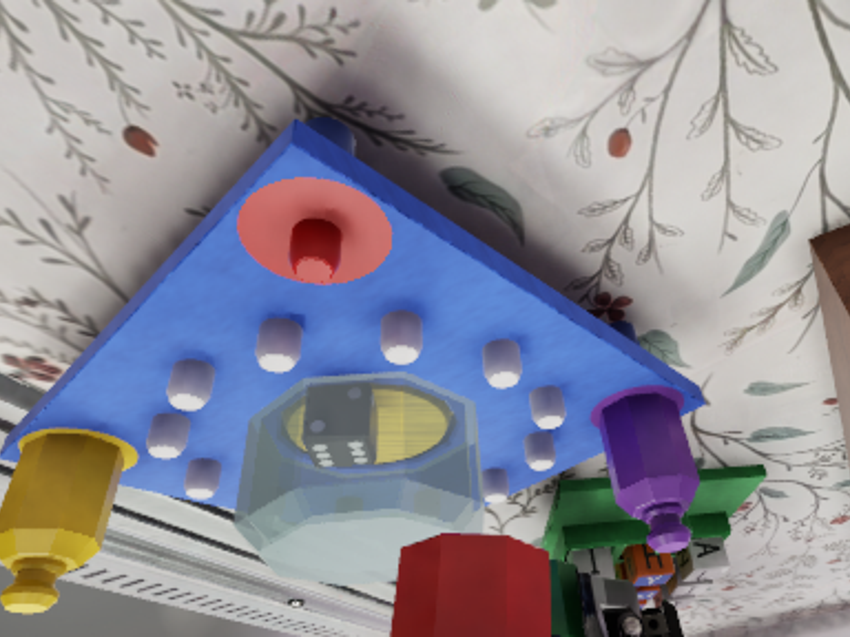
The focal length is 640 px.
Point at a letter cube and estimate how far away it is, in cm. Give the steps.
Position in the image: (705, 562)
Endpoints: (677, 566), (725, 554)
Size in the image = sqrt((725 - 677)^2 + (566 - 554)^2) = 49 px
Physical size: about 2.6 cm
Depth = focal length * physical size / size in the image = 640 * 2.6 / 49 = 34.0 cm
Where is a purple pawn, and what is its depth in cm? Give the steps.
Position in the image: (656, 447)
Endpoints: (633, 393), (672, 551)
Size in the image = sqrt((672 - 633)^2 + (551 - 393)^2) = 163 px
Physical size: about 4.2 cm
Depth = focal length * physical size / size in the image = 640 * 4.2 / 163 = 16.5 cm
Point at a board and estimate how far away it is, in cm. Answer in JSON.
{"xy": [313, 401], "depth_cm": 15.4}
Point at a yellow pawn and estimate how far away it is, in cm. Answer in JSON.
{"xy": [69, 509], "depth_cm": 15.7}
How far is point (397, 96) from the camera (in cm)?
13.3
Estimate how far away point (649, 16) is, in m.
0.125
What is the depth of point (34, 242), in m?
0.154
